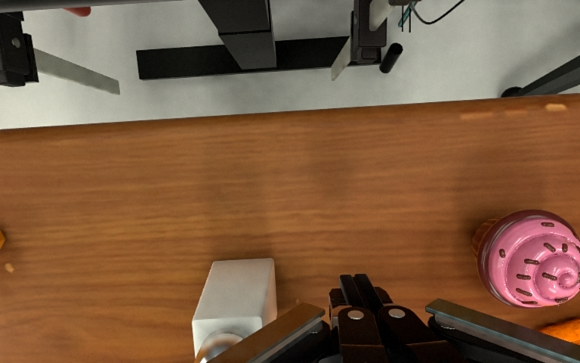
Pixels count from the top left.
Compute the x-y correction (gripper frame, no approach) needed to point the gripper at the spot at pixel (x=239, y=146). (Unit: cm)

To line the gripper up with the spot at pixel (x=239, y=146) in its own frame, it should move 5.8 cm to the left and 6.9 cm up.

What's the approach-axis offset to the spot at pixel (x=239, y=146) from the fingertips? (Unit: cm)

4.0 cm ahead.

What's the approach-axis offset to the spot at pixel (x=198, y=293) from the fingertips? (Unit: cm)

4.0 cm ahead.

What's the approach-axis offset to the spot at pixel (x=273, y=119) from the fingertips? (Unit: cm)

4.3 cm ahead.

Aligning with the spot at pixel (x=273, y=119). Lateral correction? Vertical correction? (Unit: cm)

3.9 cm to the left and 8.4 cm up.

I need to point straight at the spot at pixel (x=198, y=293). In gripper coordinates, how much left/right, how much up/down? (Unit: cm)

Move 8.3 cm to the left and 1.7 cm down.

